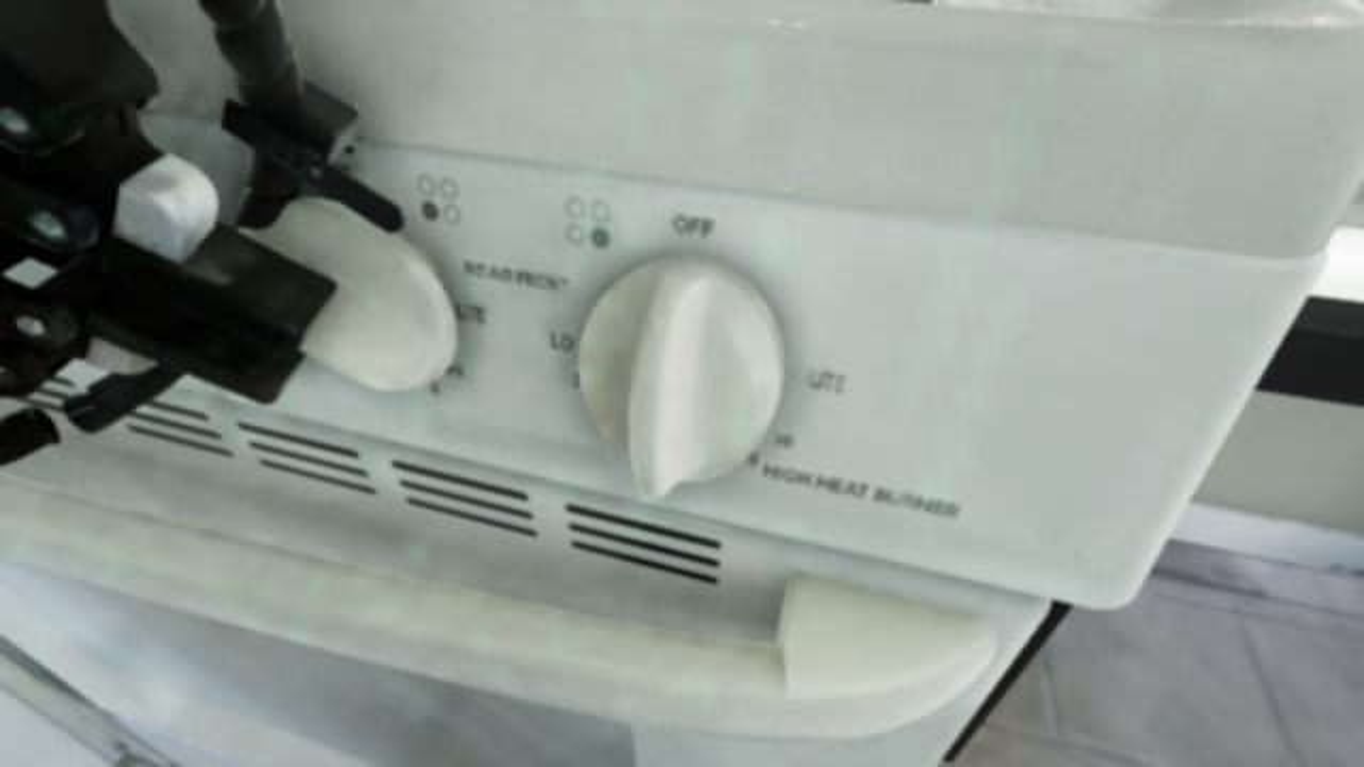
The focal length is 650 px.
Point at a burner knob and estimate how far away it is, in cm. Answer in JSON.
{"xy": [668, 361], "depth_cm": 13.0}
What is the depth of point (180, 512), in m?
0.283
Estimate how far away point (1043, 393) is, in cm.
13.9
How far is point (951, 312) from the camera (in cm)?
13.6
